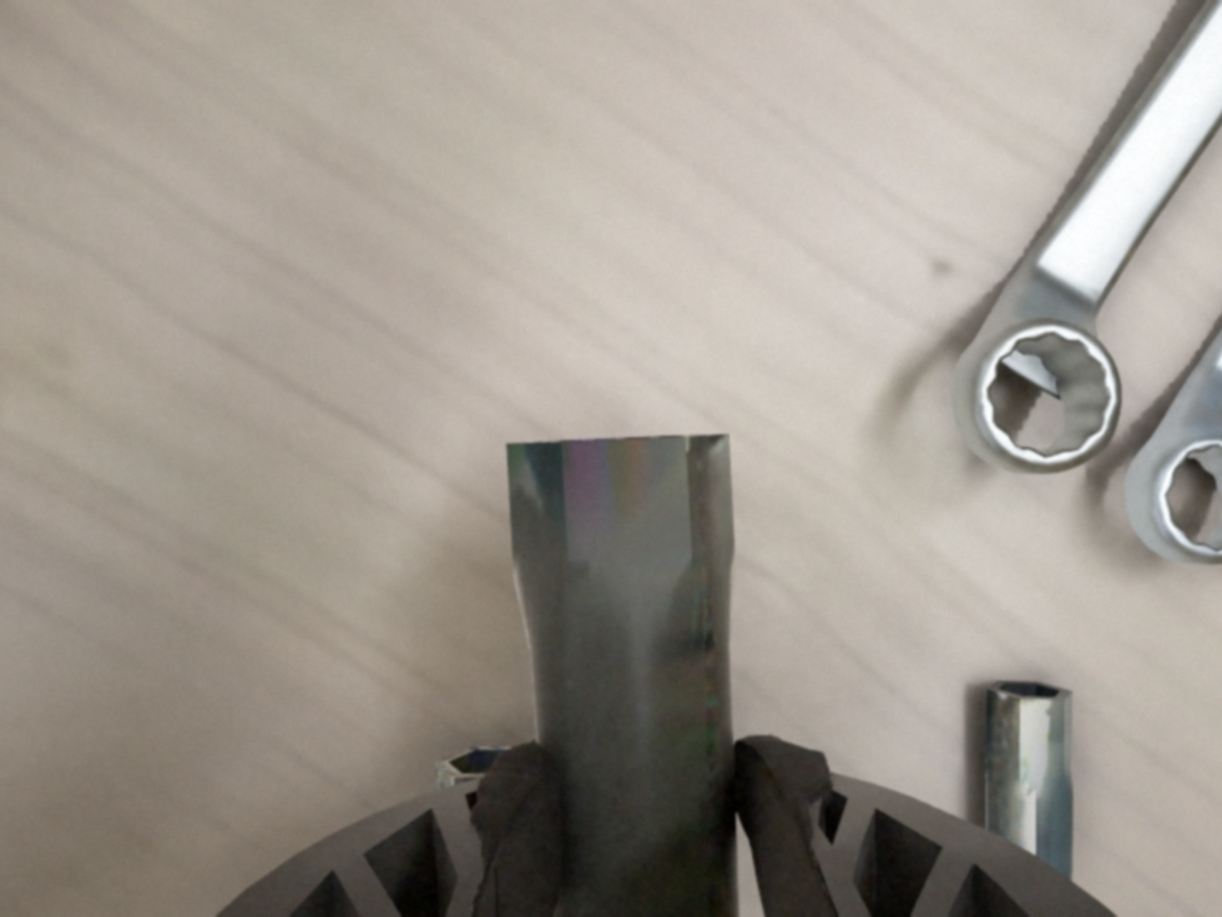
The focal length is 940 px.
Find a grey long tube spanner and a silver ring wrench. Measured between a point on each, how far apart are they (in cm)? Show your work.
Grey long tube spanner: at (600, 539), depth ≈ 9.6 cm
Silver ring wrench: at (1145, 145), depth ≈ 16.3 cm
Gap across the image ≈ 11.0 cm
Depth gap = 16.3 − 9.6 = 6.7 cm
Straight-line distance = √(gap across the image² + depth gap²) = √(11.0² + 6.7²) = 12.9 cm
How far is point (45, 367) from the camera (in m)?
0.168
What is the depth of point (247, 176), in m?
0.168
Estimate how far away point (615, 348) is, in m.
0.170
